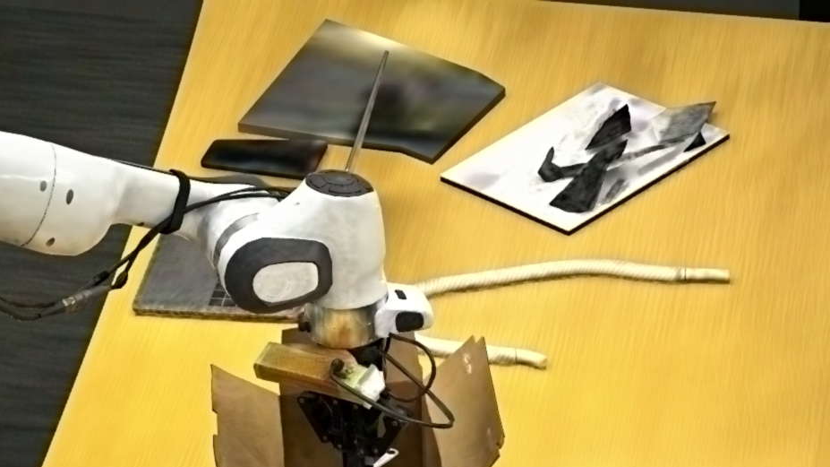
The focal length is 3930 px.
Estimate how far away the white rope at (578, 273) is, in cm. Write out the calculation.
Physical span ~ 34.2 cm
Opposite edges: (420, 282), (692, 268)
Apparent span = sqrt((692 - 420)**2 + (282 - 268)**2) = 272 px
Depth = focal length * physical span / apparent span = 3930 * 34.2 / 272 = 494.1 cm
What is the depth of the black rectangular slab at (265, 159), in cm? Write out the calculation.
Physical span ~ 16.0 cm
Opposite edges: (202, 158), (321, 160)
Apparent span = sqrt((321 - 202)**2 + (160 - 158)**2) = 119 px
Depth = focal length * physical span / apparent span = 3930 * 16.0 / 119 = 528.4 cm
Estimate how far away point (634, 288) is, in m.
4.936
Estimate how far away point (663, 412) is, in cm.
469.3
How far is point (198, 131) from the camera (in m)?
5.340
